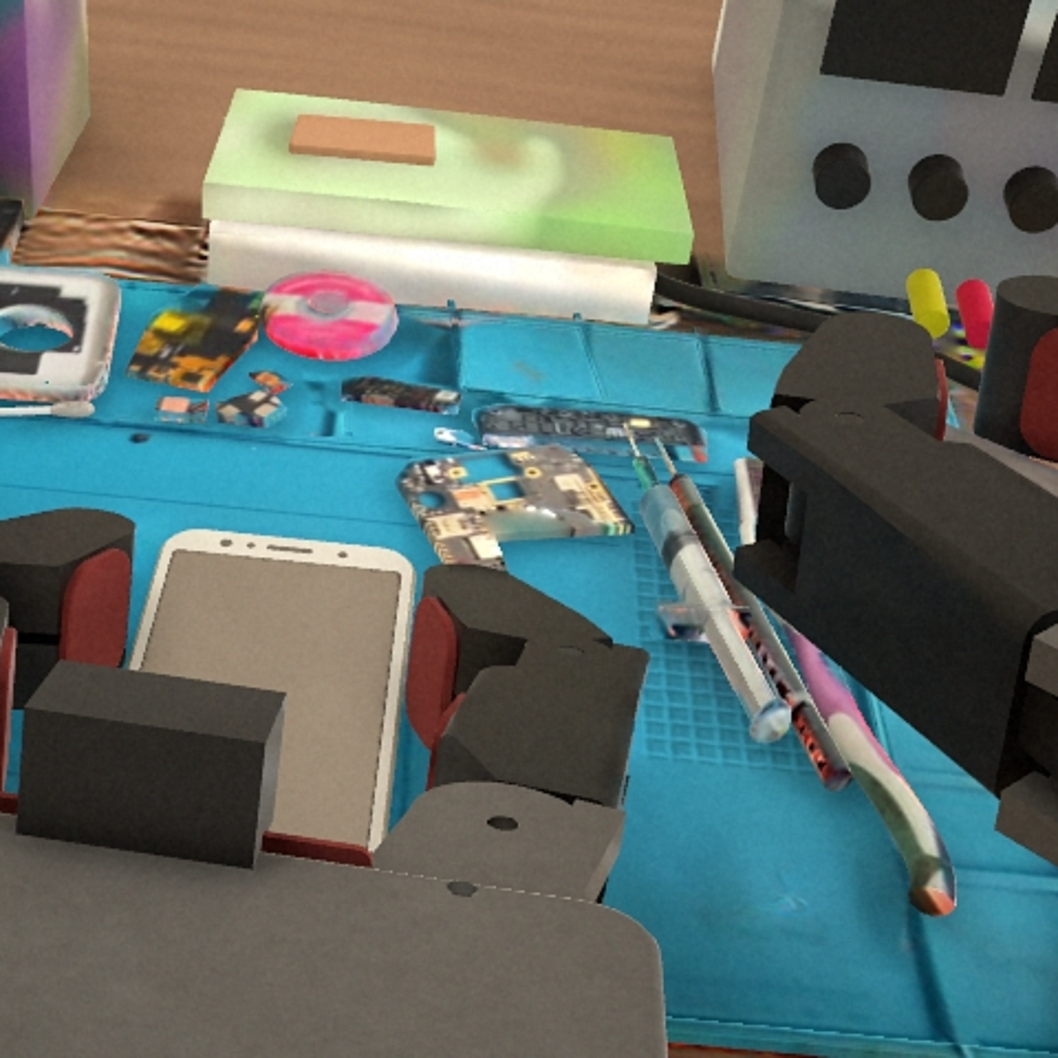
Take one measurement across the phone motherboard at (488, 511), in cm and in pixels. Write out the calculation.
Real size ≈ 6.4 cm
Endpoints: (416, 519), (614, 499)
Size in the image = √((614 − 416)² + (519 − 499)²) = 199 px
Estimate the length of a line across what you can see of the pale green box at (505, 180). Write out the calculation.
Real size ≈ 17.2 cm
Endpoints: (213, 153), (685, 198)
Size in the image = √((685 − 213)² + (198 − 153)²) = 474 px
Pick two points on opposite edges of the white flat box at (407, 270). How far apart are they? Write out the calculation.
Real size ≈ 16.0 cm
Endpoints: (209, 252), (652, 293)
Size in the image = √((652 − 209)² + (293 − 252)²) = 445 px
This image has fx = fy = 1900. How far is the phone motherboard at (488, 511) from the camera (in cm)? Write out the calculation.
Depth = focal length × real size ÷ size in the image = 1900 × 6.4 ÷ 199 = 61.1 cm
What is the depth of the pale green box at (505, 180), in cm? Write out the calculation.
Depth = focal length × real size ÷ size in the image = 1900 × 17.2 ÷ 474 = 68.9 cm
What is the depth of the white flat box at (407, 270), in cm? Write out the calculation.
Depth = focal length × real size ÷ size in the image = 1900 × 16.0 ÷ 445 = 68.3 cm
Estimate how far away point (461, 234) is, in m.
0.681
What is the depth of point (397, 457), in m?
0.611
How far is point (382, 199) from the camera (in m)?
0.673
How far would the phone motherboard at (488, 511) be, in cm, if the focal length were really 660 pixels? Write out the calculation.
Depth = focal length × real size ÷ size in the image = 660 × 6.4 ÷ 199 = 21.2 cm
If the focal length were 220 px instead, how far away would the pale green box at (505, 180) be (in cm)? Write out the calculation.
Depth = focal length × real size ÷ size in the image = 220 × 17.2 ÷ 474 = 8.0 cm
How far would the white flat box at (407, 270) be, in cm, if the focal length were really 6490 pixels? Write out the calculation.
Depth = focal length × real size ÷ size in the image = 6490 × 16.0 ÷ 445 = 233.3 cm
